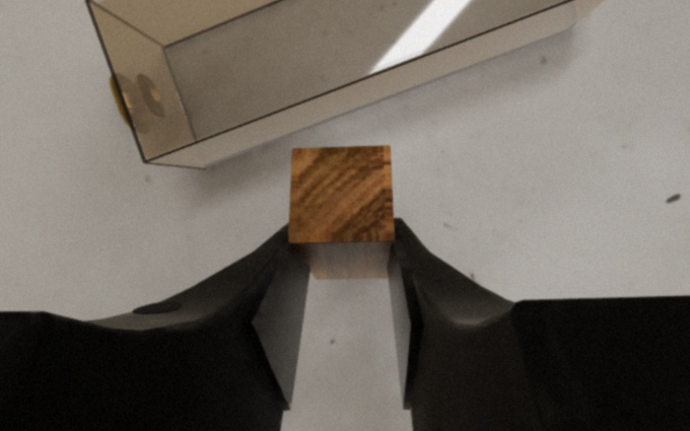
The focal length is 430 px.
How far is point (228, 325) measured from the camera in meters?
0.08

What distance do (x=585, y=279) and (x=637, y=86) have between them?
107 mm

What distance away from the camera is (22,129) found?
0.26m

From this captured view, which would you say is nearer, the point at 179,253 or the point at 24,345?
the point at 24,345

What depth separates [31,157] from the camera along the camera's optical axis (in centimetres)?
26.2

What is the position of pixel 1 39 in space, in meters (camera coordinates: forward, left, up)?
(0.259, 0.207, 0.107)

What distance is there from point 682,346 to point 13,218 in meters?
0.33

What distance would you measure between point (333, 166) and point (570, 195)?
166 mm

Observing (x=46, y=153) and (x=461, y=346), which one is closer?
(x=461, y=346)

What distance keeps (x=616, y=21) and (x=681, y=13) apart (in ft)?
0.11

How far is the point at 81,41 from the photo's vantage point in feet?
0.83

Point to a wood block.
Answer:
[338, 188]

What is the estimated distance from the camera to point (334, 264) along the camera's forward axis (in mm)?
143

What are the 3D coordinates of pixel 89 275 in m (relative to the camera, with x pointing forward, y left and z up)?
(0.263, 0.155, -0.036)

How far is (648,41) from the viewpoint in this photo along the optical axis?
0.722ft

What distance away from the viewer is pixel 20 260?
0.27 metres

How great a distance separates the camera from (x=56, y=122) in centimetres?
25.9

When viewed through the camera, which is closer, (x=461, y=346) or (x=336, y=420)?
(x=461, y=346)
